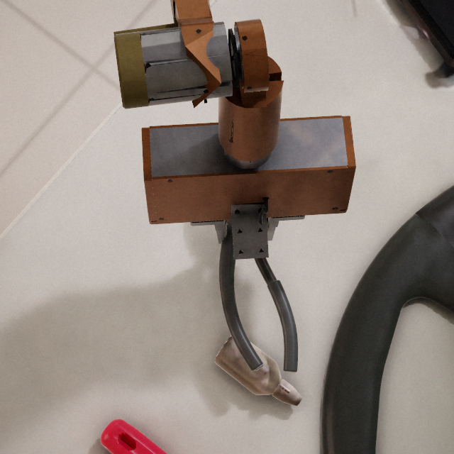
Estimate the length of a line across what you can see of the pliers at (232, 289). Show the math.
Real size: about 11.1 cm
Opposite edges: (222, 240), (250, 370)
Size in pixels = sqrt((250 - 222)^2 + (370 - 240)^2) = 133 px
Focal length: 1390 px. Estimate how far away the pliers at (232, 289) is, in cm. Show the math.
Depth = focal length * real size / size in pixels = 1390 * 11.1 / 133 = 116.0 cm
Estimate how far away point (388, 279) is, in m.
1.19
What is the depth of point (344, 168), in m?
1.01
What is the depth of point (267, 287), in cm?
115.4
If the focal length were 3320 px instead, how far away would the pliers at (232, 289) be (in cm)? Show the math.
Depth = focal length * real size / size in pixels = 3320 * 11.1 / 133 = 277.1 cm
